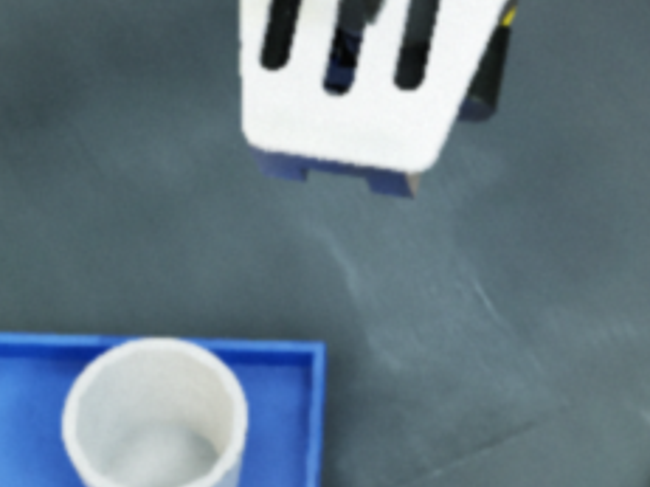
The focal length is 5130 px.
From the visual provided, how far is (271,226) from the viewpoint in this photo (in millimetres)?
1340

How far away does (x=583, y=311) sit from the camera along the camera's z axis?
1325mm

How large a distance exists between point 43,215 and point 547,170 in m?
0.132

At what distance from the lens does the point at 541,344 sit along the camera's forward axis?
1321 millimetres

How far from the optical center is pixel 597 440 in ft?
4.289

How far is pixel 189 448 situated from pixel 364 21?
9.08 inches

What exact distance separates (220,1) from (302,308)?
0.095m

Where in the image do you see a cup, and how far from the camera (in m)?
[178,468], 1.300 m

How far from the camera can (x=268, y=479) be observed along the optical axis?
1.302 m

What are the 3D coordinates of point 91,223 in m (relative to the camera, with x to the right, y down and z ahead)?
(-0.061, -0.005, 1.343)

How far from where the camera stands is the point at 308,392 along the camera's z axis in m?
1.313

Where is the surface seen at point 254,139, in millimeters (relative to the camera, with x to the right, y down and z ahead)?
(-15, -22, 1088)

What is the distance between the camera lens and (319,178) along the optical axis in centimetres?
134.6

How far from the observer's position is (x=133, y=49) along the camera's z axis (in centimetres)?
136.7
